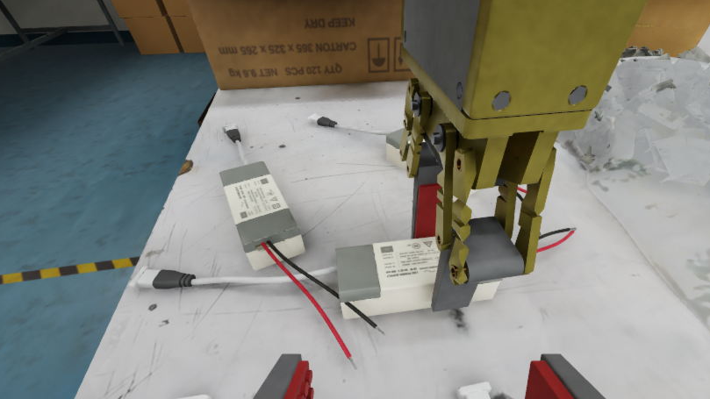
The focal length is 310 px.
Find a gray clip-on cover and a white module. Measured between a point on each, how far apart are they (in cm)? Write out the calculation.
Gray clip-on cover: pixel (264, 230), depth ≈ 21.7 cm
White module: pixel (251, 204), depth ≈ 23.7 cm
Offset in the image plane ≈ 2.8 cm
Depth offset = 23.7 - 21.7 = 2.0 cm
Distance = √(offset in the image plane² + depth offset²) = √(2.8² + 2.0²) = 3.4 cm
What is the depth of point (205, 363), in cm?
17.9
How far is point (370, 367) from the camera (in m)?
0.177
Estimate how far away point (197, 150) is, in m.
0.352
